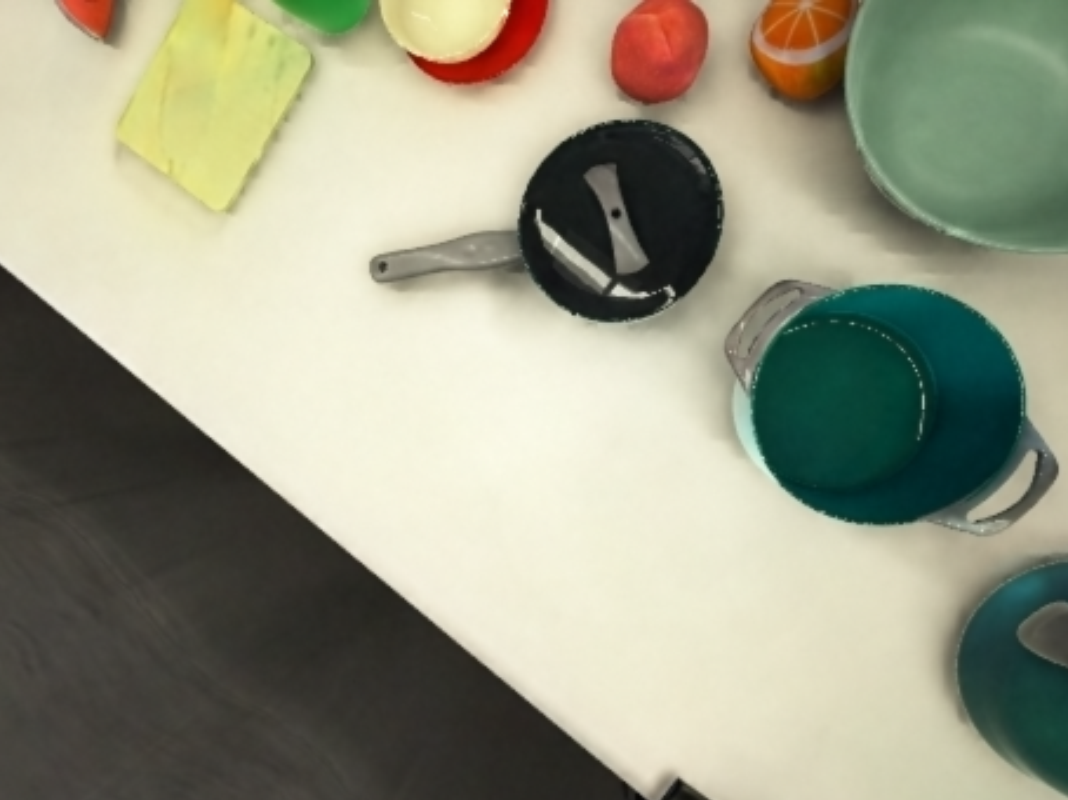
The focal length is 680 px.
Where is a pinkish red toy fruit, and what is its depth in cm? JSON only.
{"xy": [648, 41], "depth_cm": 36.0}
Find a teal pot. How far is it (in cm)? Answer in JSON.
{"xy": [824, 405], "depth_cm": 39.1}
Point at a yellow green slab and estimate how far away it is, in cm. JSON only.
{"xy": [210, 57], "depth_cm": 47.0}
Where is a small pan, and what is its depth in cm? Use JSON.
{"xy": [462, 257], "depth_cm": 41.6}
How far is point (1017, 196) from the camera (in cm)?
35.3
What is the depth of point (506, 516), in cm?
44.4
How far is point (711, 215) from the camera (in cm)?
37.5
